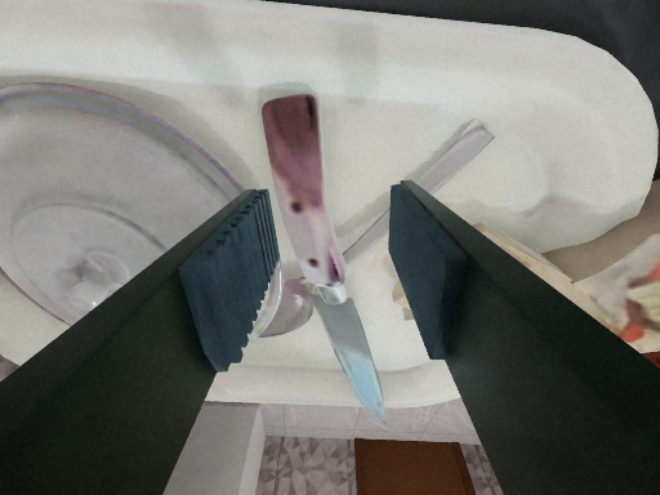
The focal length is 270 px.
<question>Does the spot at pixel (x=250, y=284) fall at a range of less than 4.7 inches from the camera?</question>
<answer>yep</answer>
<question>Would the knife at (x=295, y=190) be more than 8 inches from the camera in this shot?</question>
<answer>nope</answer>
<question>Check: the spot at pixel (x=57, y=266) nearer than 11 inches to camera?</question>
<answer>yep</answer>
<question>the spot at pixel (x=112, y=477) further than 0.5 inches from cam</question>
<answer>yep</answer>
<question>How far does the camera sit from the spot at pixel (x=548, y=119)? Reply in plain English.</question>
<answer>Somewhere near 3.8 inches.</answer>
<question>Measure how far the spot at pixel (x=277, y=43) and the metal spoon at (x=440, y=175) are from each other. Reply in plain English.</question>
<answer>Approximately 3.1 inches.</answer>
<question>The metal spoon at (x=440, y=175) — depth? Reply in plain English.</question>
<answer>4.6 inches.</answer>
